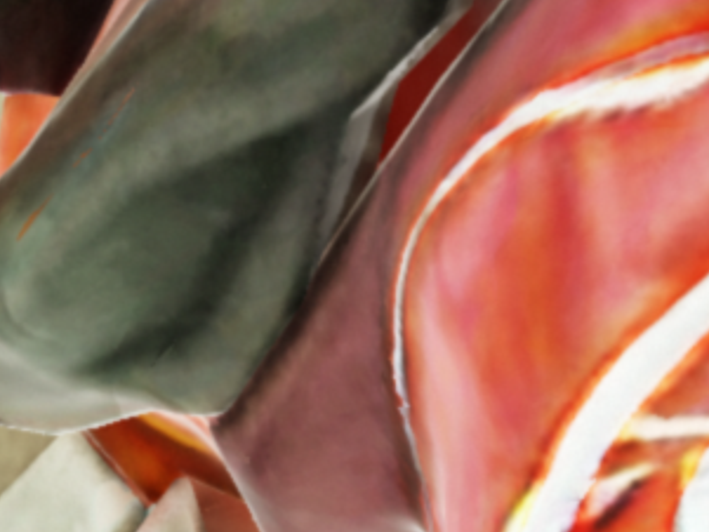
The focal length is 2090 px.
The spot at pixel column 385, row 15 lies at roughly 18.4 in from the camera.
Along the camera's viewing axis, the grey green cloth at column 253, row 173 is 19.1 in out.
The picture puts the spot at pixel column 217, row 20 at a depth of 19.0 in.
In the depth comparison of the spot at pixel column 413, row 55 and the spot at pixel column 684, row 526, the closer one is the spot at pixel column 684, row 526.
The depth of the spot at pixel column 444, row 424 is 17.7 in.
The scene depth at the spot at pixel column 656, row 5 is 15.8 in.
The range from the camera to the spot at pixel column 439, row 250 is 16.9 in.
